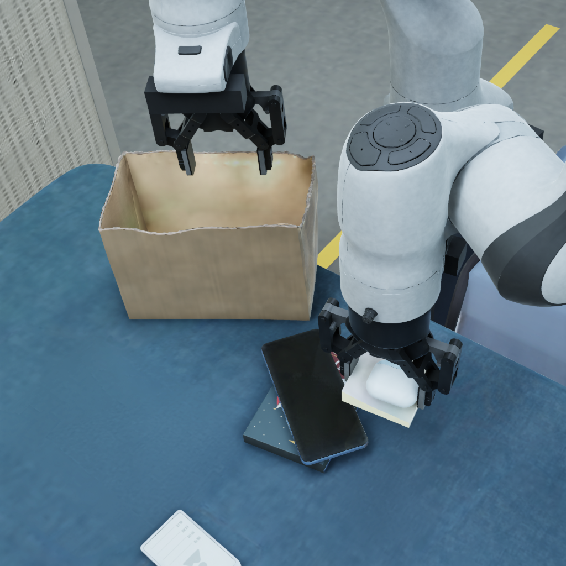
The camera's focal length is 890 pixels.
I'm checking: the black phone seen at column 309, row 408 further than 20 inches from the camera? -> Yes
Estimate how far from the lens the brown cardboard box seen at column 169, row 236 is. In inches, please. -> 38.2 inches
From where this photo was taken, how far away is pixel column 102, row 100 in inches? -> 78.8 inches
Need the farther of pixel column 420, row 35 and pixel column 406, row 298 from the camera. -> Pixel column 420, row 35
